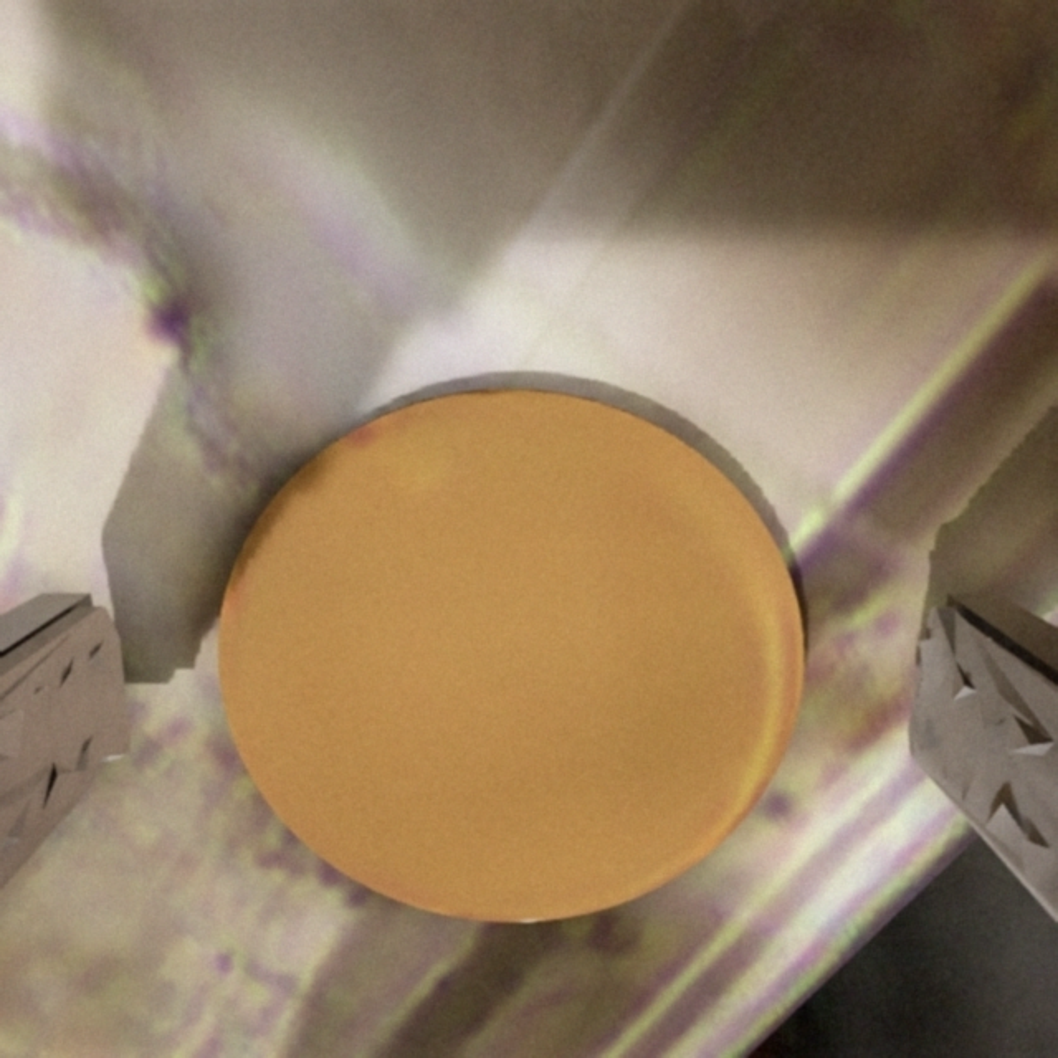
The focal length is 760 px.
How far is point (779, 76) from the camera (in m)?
0.06
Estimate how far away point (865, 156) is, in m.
0.06
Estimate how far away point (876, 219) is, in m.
0.07
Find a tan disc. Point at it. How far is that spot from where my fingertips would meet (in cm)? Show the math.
Where the fingertips would meet: at (517, 678), depth ≈ 7.0 cm
Tan disc: at (548, 721), depth ≈ 7.6 cm
Forward = object depth - fingertip depth = 7.6 - 7.0 = 0.6 cm
Right of the fingertips ≈ 0.3 cm
Down from the fingertips ≈ 0.6 cm
Straight-line distance = √(forward² + right² + down²) = √(0.6² + 0.3² + 0.6²) = 0.9 cm
